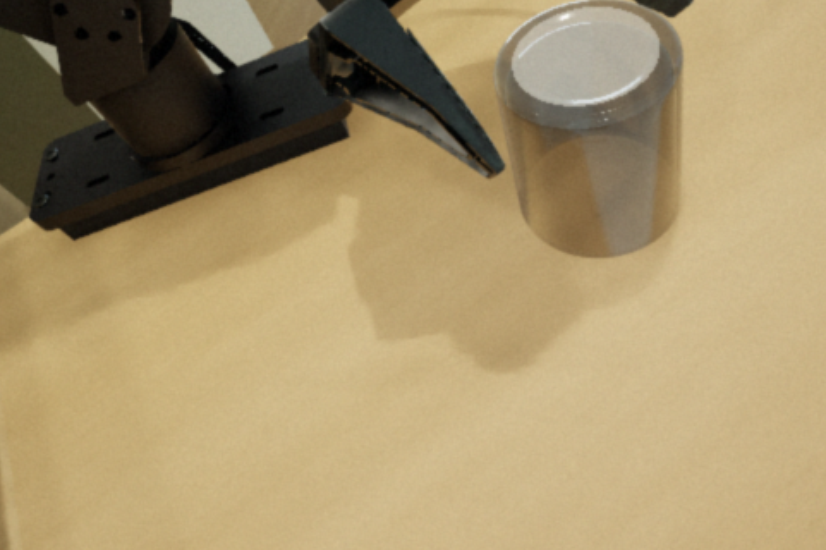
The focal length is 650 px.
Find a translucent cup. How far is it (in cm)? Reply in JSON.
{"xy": [577, 136], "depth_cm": 22.4}
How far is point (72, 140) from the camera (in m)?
0.410
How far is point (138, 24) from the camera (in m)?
0.287
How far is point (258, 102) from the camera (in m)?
0.376
